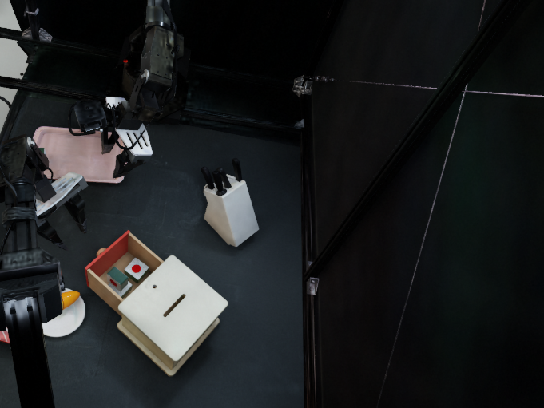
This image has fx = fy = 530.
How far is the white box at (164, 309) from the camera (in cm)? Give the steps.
Real size ≈ 27.8 cm
Opposite edges: (97, 251), (202, 342)
Apparent size = √((202 − 97)² + (342 − 251)²) = 139 px
Distance from the camera = focal length × real size ÷ apparent size = 530 × 27.8 ÷ 139 = 106.0 cm
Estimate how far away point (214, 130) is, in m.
1.376
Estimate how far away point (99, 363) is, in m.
1.015
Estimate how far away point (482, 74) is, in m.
0.632
